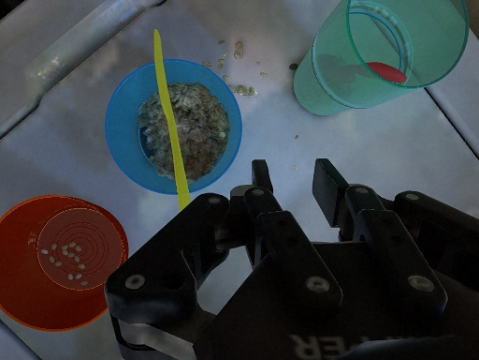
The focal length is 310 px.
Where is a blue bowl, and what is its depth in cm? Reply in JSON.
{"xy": [133, 166], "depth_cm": 28.8}
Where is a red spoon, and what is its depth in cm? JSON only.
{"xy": [395, 76], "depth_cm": 18.1}
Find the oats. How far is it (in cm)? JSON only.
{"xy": [217, 111], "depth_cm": 29.8}
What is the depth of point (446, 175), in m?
0.36
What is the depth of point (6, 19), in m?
0.30
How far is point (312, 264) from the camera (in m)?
0.08
